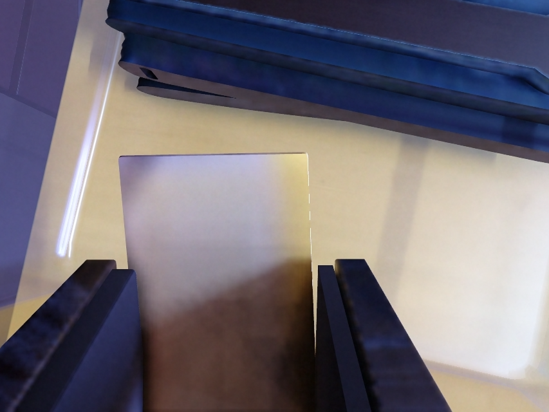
1. distance camera the spot at (165, 304)
77 mm
2. From where the camera stands, is the spot at (137, 367) or the spot at (545, 150) closer?
the spot at (137, 367)
3. Could you tell me how far apart the spot at (465, 44) and the spot at (545, 150) really are?
61 mm
4. Which of the two, the spot at (84, 281) or the spot at (465, 44), is further from the camera?
the spot at (465, 44)
5. What's the camera's distance to the spot at (494, 9)?
191 mm
6. The spot at (165, 304) to the spot at (494, 9), how far?
170 mm
7. Find the distance between the spot at (81, 311) and the camera.
60 mm
